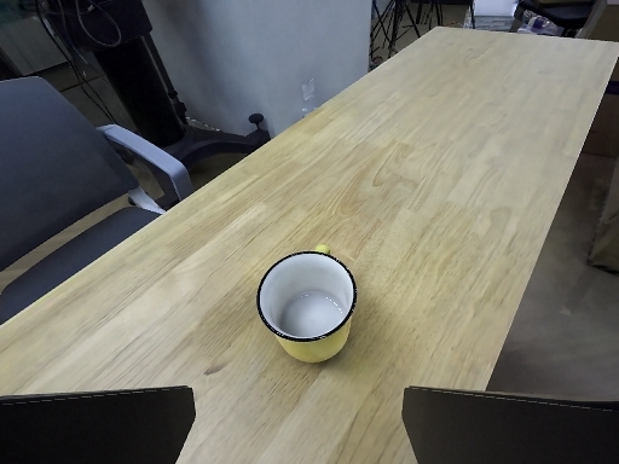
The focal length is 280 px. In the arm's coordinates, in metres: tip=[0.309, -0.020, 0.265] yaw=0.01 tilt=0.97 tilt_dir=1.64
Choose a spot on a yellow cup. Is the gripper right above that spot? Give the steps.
Yellow cup: pixel (320, 285)
Where the gripper would land: (329, 448)
Error right in the image ≈ -0.001 m
Error up in the image ≈ 0.153 m
Image right, in the arm's axes = (cos(yaw), sin(yaw)) = (cos(0.01), sin(0.01)) = (1.000, 0.010)
Image up, in the arm's axes = (-sin(yaw), cos(yaw)) = (-0.010, 1.000)
Move = error right × image right + error up × image up = -0.001 × (1.000, 0.010) + 0.153 × (-0.010, 1.000) = (-0.003, 0.153) m
Goal = tip + move = (0.309, -0.020) + (-0.003, 0.153) = (0.306, 0.133) m
Distance to move = √((-0.003)² + 0.153²) = 0.153 m
Lined up (within 0.02 m)? 0.153 ≥ 0.02, so no
